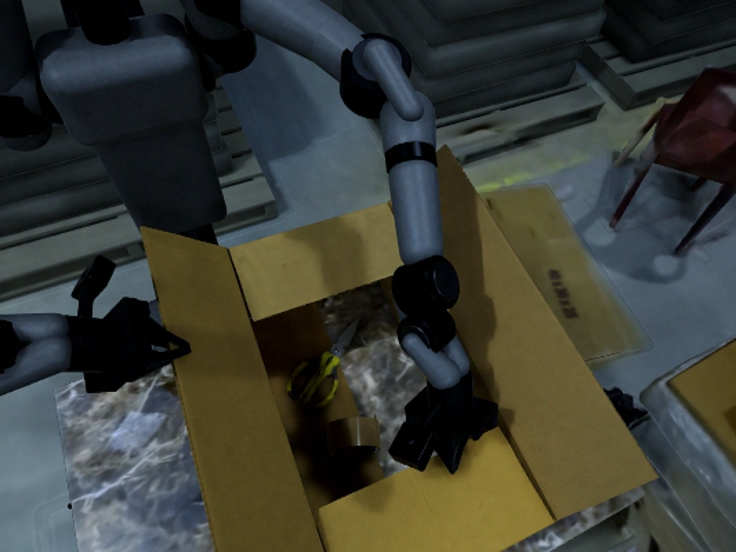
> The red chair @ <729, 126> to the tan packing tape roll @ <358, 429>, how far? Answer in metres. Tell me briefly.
About 1.685 m apart.
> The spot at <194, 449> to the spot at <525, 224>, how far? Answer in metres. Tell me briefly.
About 1.882 m apart.
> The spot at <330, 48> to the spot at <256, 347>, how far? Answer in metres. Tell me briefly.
About 0.411 m apart.
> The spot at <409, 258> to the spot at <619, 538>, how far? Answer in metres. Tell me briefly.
About 1.360 m apart.
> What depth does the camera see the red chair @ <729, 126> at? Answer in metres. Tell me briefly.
Somewhere near 1.681 m.
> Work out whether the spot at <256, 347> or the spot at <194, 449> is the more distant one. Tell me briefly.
The spot at <256, 347> is the more distant one.
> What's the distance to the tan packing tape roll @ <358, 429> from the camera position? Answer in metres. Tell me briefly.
About 0.842 m from the camera.
